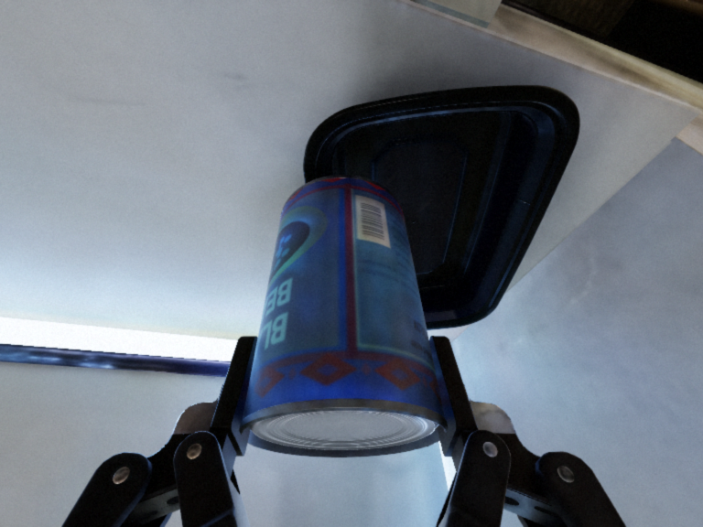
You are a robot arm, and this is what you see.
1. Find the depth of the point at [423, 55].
17.2 cm
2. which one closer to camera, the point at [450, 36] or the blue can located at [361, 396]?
the blue can located at [361, 396]
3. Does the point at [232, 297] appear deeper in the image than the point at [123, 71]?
yes
